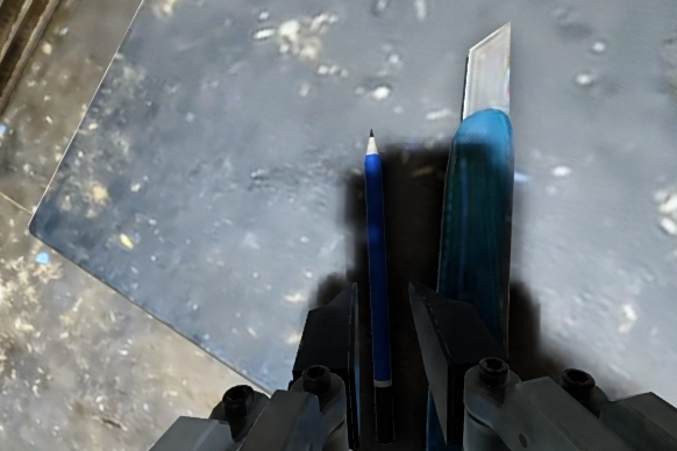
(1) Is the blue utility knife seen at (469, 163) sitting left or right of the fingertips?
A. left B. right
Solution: B
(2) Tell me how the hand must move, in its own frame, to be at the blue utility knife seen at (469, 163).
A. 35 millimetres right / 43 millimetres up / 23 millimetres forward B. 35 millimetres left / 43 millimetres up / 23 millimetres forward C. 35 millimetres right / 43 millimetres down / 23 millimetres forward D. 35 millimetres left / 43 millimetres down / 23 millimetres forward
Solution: A
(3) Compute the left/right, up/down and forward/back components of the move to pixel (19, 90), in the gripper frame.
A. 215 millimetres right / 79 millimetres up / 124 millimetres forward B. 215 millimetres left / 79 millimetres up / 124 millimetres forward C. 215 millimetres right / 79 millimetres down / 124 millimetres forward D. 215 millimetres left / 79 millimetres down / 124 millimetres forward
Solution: B
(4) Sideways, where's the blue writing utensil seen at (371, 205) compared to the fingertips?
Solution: 3 millimetres left
